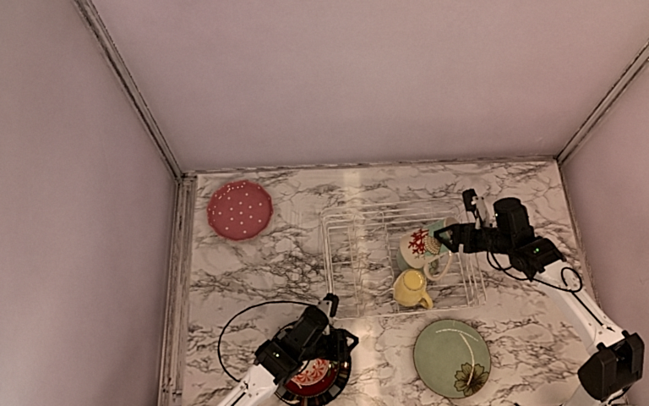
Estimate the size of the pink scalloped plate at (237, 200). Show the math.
Physical span ≈ 19.3 cm
Opposite edges: (207, 216), (272, 205)
Span in the image = sqrt((272 - 207)^2 + (216 - 205)^2) = 66 px
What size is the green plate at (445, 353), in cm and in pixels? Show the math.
Physical span ≈ 20.0 cm
Opposite edges: (452, 319), (452, 399)
Span in the image = 399 - 319 = 80 px
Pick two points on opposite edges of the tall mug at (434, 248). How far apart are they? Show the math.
Physical span ≈ 12.7 cm
Opposite edges: (425, 225), (445, 274)
Span in the image = sqrt((445 - 425)^2 + (274 - 225)^2) = 53 px
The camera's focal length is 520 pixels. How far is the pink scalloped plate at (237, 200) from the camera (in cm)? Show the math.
Depth = focal length * physical span / span in the image = 520 * 19.3 / 66 = 152.1 cm
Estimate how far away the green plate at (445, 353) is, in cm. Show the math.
Depth = focal length * physical span / span in the image = 520 * 20.0 / 80 = 130.0 cm
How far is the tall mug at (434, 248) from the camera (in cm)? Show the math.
Depth = focal length * physical span / span in the image = 520 * 12.7 / 53 = 124.6 cm
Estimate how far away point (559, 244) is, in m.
1.511
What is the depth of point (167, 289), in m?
1.502
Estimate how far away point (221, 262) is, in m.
1.491
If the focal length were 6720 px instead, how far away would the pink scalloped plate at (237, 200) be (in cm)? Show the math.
Depth = focal length * physical span / span in the image = 6720 * 19.3 / 66 = 1965.1 cm
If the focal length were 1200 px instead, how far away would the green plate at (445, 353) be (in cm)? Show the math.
Depth = focal length * physical span / span in the image = 1200 * 20.0 / 80 = 300.0 cm
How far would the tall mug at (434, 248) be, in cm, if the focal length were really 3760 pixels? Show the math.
Depth = focal length * physical span / span in the image = 3760 * 12.7 / 53 = 901.0 cm
